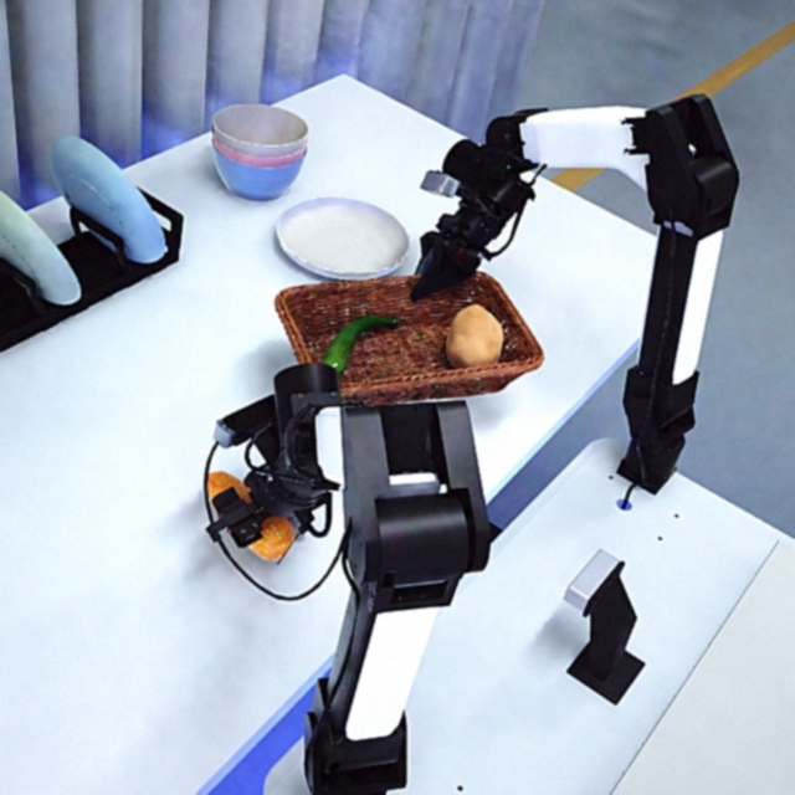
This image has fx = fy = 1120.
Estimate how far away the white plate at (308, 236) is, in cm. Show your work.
Physical span: about 19.1 cm
Opposite edges: (278, 237), (409, 237)
Span in the image = 409 - 278 = 131 px
Distance = focal length * physical span / span in the image = 1120 * 19.1 / 131 = 163.3 cm
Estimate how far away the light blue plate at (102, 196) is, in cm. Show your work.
Physical span: about 18.7 cm
Opposite edges: (50, 147), (165, 249)
Span in the image = sqrt((165 - 50)^2 + (249 - 147)^2) = 154 px
Distance = focal length * physical span / span in the image = 1120 * 18.7 / 154 = 136.0 cm
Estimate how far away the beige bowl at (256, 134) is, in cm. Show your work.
Physical span: about 14.4 cm
Opposite edges: (213, 131), (309, 131)
Span in the image = 309 - 213 = 96 px
Distance = focal length * physical span / span in the image = 1120 * 14.4 / 96 = 168.0 cm
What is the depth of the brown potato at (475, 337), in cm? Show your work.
Physical span: about 6.5 cm
Opposite edges: (447, 337), (503, 337)
Span in the image = 503 - 447 = 56 px
Distance = focal length * physical span / span in the image = 1120 * 6.5 / 56 = 130.0 cm
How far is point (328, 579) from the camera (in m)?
1.164
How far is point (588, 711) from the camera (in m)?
1.109
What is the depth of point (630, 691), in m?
1.135
